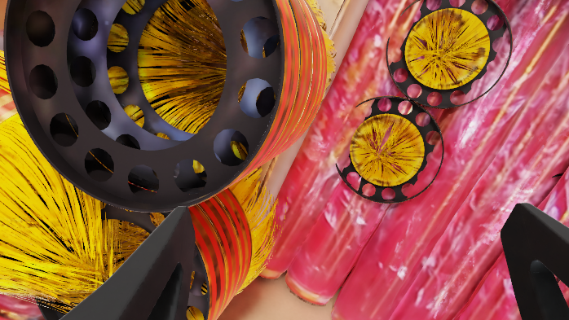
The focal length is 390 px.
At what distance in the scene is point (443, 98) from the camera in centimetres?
54.3

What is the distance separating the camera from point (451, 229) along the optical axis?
564 millimetres

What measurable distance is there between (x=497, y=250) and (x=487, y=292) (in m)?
0.07

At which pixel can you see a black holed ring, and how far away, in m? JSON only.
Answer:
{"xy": [129, 74], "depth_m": 0.289}

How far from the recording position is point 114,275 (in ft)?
0.26

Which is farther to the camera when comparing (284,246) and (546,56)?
(284,246)

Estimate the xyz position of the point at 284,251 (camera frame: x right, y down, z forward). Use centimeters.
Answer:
(0.1, 15.2, 65.0)

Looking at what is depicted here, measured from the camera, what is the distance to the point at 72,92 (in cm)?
22.8

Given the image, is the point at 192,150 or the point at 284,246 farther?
the point at 284,246

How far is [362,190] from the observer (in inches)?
23.74

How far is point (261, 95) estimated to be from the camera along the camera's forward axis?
10.51 inches

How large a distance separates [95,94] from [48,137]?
42mm

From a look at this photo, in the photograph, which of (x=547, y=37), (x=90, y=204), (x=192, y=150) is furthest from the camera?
(x=547, y=37)

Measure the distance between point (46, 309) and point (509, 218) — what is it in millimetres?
371

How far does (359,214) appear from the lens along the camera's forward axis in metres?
0.61

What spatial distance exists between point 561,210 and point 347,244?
11.45 inches

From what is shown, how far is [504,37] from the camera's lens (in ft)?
1.67

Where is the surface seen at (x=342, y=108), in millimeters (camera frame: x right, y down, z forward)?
(88, -78, 587)
